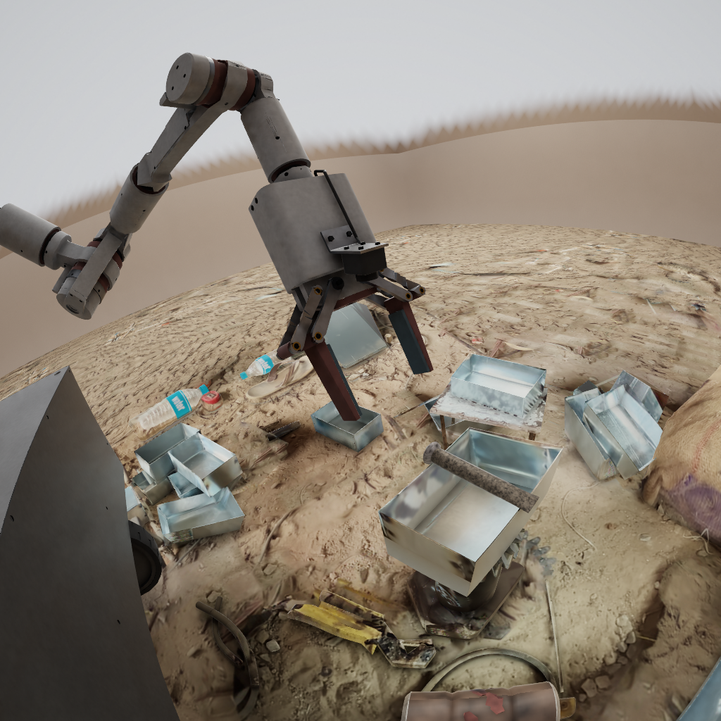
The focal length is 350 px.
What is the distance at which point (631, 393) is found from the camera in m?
0.524

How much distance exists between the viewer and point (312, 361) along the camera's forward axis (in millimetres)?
265

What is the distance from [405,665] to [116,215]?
0.677 m

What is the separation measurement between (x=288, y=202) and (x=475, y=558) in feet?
1.212

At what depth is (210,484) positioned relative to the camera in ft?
2.070

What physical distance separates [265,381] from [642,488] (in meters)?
1.061

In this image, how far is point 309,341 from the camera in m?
0.248

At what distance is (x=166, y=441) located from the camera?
797mm

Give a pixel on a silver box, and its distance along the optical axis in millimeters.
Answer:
(472,381), 676 millimeters

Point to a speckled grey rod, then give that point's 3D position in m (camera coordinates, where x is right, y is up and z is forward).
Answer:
(488, 486), at (0.122, -0.120, 0.309)

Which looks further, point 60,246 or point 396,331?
point 60,246

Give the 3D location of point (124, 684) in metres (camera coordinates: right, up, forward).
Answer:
(-0.165, -0.227, 0.131)

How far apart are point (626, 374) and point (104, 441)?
3.073 feet

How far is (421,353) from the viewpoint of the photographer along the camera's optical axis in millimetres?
304

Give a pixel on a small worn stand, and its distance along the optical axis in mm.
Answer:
(461, 408), 617 mm

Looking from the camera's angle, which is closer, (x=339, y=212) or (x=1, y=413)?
(x=339, y=212)

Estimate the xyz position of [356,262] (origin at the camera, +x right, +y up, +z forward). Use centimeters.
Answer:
(-0.3, 6.8, 23.8)

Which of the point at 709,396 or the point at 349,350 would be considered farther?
the point at 349,350

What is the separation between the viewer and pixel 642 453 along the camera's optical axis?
482mm

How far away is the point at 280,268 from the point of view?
0.261 m

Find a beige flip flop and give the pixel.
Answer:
(291, 379)
